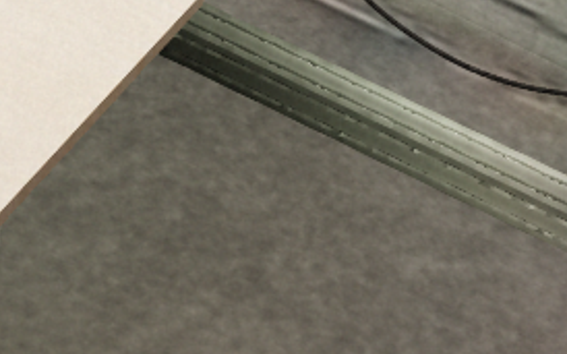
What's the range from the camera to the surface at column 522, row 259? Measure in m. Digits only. 1.89
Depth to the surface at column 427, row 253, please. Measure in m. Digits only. 1.87
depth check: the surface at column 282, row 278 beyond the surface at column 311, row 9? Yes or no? No.
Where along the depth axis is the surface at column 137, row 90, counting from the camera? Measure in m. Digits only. 1.96
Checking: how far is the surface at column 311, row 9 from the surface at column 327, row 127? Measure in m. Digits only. 0.23
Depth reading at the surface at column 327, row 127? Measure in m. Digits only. 1.96
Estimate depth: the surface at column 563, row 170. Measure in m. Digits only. 2.00
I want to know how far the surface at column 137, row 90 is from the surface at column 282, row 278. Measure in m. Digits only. 0.32
